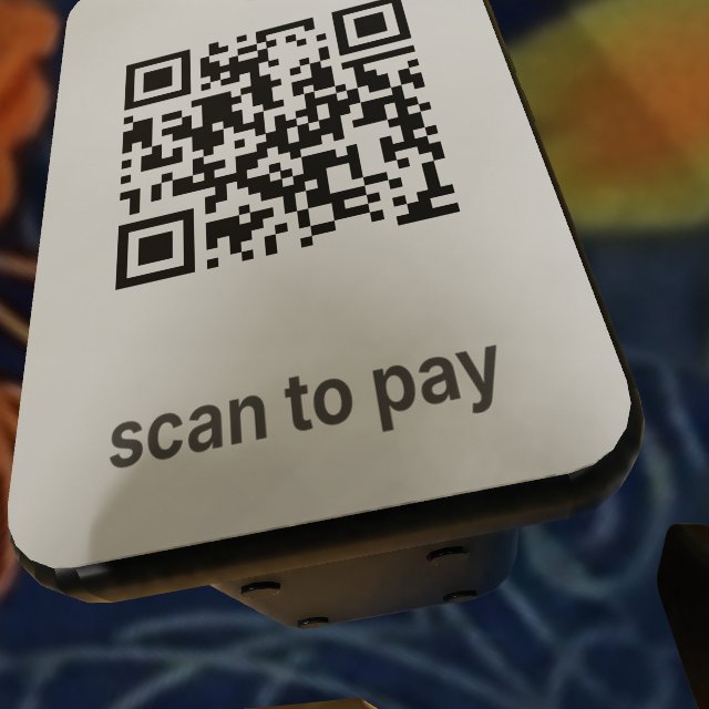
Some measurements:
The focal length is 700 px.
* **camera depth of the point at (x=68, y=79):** 16.0 centimeters
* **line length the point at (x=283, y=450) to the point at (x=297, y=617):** 6.8 centimeters
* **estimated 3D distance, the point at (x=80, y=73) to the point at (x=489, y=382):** 12.2 centimeters
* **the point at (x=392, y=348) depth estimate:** 11.0 centimeters
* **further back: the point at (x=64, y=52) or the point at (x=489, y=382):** the point at (x=64, y=52)
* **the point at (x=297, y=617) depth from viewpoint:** 15.6 centimeters
